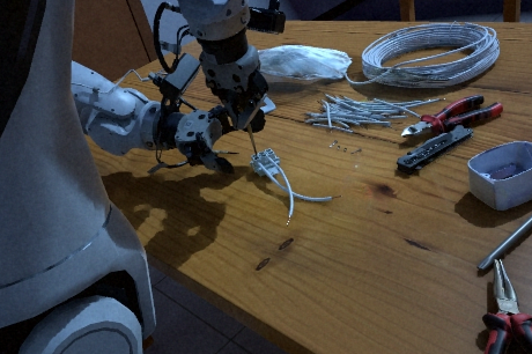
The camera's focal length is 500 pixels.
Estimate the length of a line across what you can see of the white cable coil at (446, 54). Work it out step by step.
Physical size ~ 25.1 cm
Edges: (362, 54), (498, 54)
Apparent size = 498 - 362 = 136 px
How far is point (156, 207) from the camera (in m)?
0.80
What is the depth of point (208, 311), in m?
1.69
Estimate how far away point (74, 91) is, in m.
0.81
